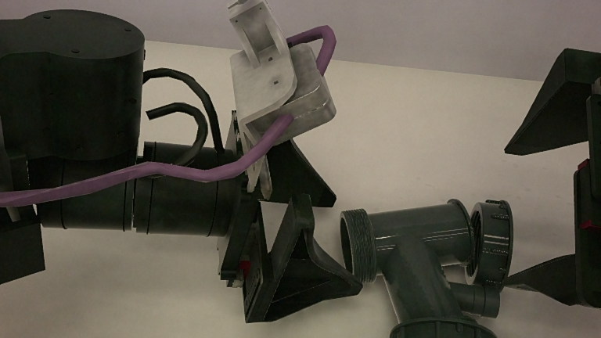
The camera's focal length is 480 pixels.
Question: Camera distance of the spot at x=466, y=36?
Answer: approx. 51.3 centimetres

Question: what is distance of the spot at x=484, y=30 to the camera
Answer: approx. 50.4 centimetres

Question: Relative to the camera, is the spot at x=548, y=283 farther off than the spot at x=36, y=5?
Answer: no

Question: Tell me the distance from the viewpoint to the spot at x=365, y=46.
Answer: approx. 55.2 centimetres

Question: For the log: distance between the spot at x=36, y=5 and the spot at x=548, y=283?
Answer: approx. 67.2 centimetres

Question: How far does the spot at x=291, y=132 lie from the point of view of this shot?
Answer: approx. 24.1 centimetres

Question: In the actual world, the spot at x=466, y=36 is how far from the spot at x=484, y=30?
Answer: approx. 1.9 centimetres

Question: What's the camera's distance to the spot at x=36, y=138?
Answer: approx. 22.7 centimetres

